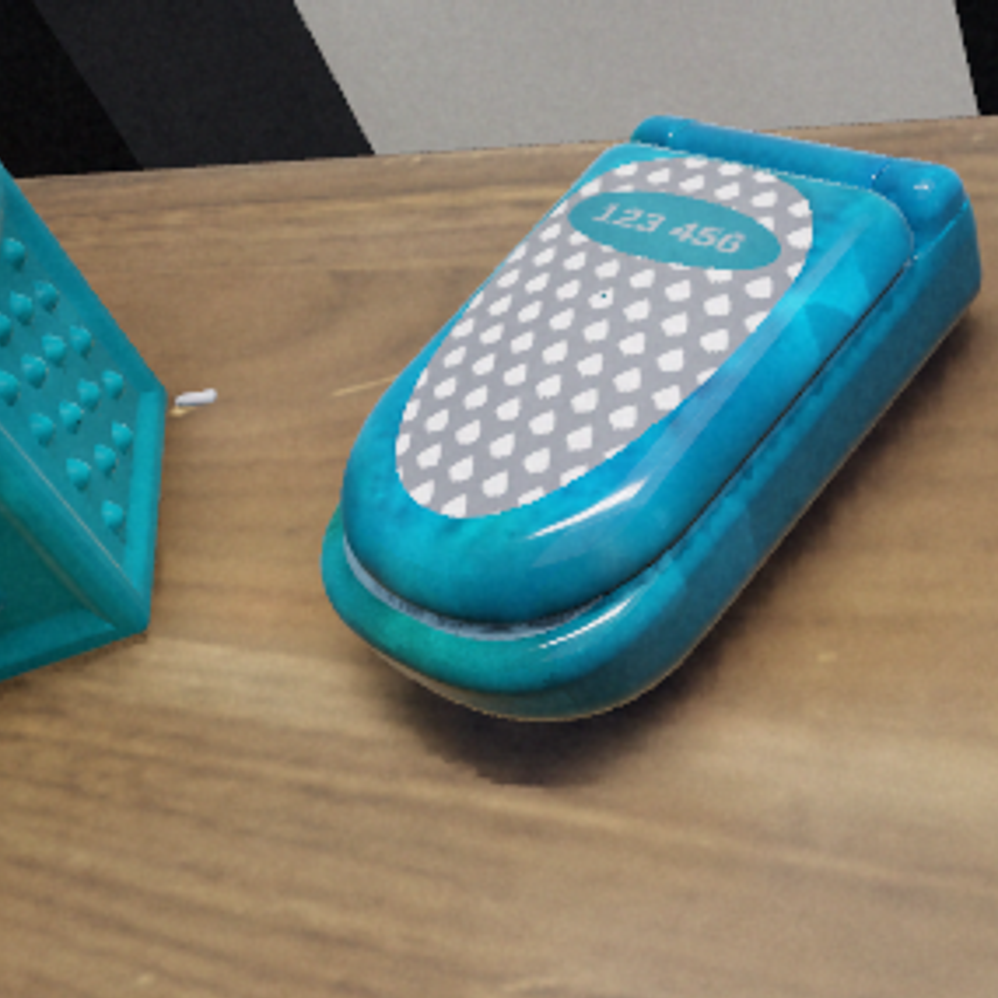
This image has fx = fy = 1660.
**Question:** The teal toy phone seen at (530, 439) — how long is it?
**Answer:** Looks like 8.6 cm.

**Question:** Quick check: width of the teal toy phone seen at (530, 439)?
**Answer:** Probably around 5.1 cm.

